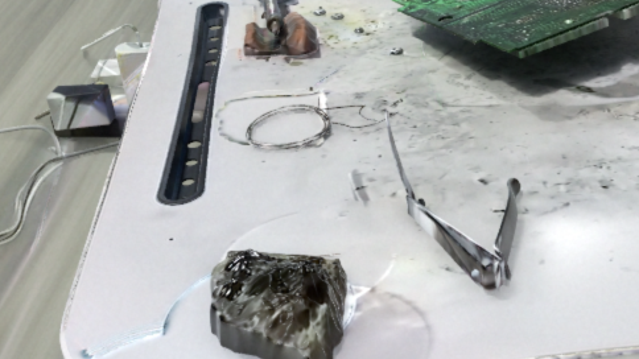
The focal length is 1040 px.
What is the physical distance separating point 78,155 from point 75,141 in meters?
0.03

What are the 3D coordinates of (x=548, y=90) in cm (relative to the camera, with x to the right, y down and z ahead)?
(13.1, -5.1, 59.5)

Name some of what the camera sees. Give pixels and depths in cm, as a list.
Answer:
- silver nail clipper [473,259]: 43.7 cm

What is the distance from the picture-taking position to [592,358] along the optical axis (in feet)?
1.30

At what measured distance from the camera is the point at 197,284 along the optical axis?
1.533ft

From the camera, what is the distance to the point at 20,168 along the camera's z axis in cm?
113.2

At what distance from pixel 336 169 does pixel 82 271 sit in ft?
0.46

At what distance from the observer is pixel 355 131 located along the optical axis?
0.58 m

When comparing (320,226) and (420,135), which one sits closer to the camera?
(320,226)

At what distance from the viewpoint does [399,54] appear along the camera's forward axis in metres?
0.66

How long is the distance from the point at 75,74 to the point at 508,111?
87.5 centimetres

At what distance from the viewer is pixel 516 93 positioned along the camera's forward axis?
0.60 meters

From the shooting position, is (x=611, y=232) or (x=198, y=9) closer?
(x=611, y=232)

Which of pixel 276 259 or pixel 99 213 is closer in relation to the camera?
pixel 276 259

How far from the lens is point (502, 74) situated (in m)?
0.62

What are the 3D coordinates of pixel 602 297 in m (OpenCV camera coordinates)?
(0.117, 0.049, 0.425)

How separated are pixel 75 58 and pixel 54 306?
56.5 cm

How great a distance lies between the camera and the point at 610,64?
61.5cm
